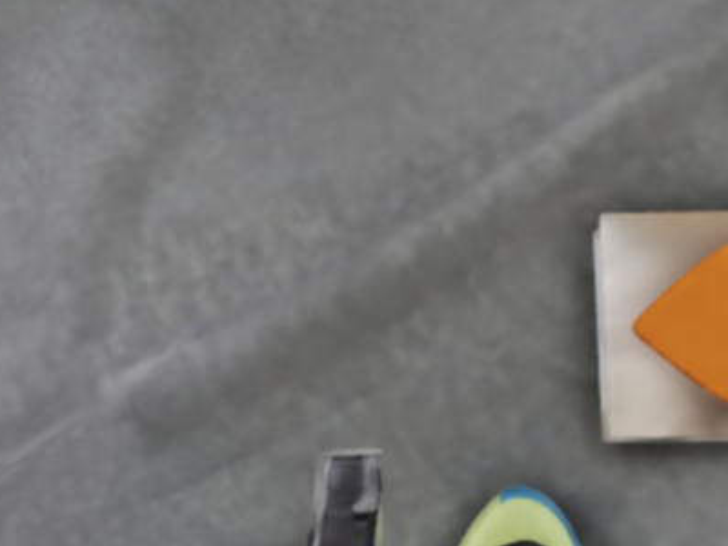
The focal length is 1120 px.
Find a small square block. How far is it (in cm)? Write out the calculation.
Pixel: (719, 368)
Edges: (712, 211), (717, 440)
Apparent size = √((717 − 712)² + (440 − 211)²) = 229 px
Physical size ≈ 5.1 cm
Depth = focal length × physical size ÷ apparent size = 1120 × 5.1 ÷ 229 = 24.9 cm
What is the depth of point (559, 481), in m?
0.259
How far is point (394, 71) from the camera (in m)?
0.287
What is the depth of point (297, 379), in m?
0.265
